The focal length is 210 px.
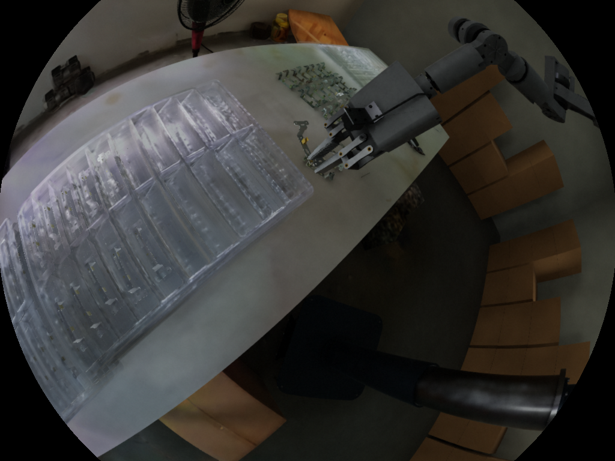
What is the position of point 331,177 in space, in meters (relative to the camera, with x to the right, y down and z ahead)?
(0.069, -0.148, 0.587)

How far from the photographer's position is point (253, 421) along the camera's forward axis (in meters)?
0.538

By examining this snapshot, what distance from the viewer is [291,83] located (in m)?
0.680

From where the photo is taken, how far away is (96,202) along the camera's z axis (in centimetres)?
23.1

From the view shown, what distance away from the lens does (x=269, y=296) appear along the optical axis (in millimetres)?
456

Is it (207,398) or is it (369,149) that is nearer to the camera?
(369,149)

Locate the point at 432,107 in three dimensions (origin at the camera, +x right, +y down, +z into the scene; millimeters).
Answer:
(146, -144, 189)

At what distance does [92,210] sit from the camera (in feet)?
0.748

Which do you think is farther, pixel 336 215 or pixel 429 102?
pixel 336 215

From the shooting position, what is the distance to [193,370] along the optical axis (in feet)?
1.116

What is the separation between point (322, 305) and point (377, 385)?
1.609ft

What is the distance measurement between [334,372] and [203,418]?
67.6 cm

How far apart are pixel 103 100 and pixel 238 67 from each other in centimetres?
50.4

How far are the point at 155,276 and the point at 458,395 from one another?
2.267 feet

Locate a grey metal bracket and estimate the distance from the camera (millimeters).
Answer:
[302, 139], 376 millimeters

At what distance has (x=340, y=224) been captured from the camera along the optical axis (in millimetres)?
585

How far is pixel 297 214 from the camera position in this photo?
21.23 inches

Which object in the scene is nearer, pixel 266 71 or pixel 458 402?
pixel 458 402
